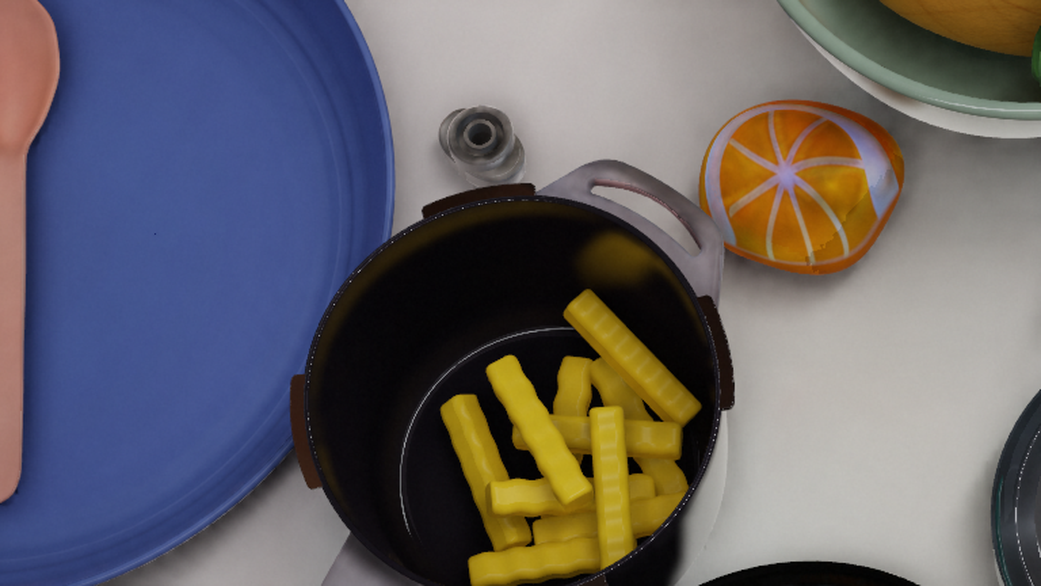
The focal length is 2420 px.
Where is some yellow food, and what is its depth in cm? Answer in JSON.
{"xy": [622, 536], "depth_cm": 68.5}
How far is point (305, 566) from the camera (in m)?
0.72
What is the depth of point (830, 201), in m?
0.70
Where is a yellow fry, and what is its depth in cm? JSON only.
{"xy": [559, 525], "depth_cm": 70.1}
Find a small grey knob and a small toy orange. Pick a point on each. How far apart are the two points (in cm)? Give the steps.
Small grey knob: at (464, 145), depth ≈ 74.6 cm
Small toy orange: at (832, 202), depth ≈ 70.1 cm
Offset in the image plane ≈ 11.0 cm
Depth offset = 74.6 - 70.1 = 4.5 cm
Straight-line distance = sqrt(offset in the image plane^2 + depth offset^2) = sqrt(11.0^2 + 4.5^2) = 11.9 cm
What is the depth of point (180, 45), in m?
0.78
